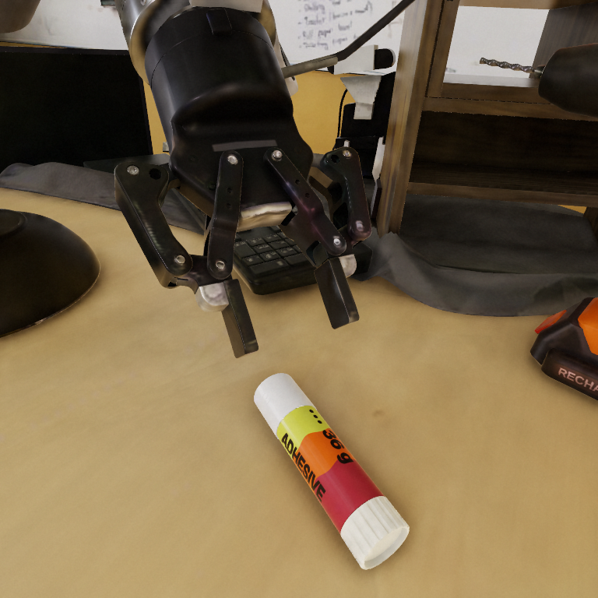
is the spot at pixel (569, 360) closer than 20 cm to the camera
no
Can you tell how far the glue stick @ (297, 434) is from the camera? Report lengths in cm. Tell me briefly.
22.6 cm, roughly.
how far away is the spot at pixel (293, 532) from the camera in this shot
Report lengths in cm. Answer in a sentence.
That's 20.6 cm.
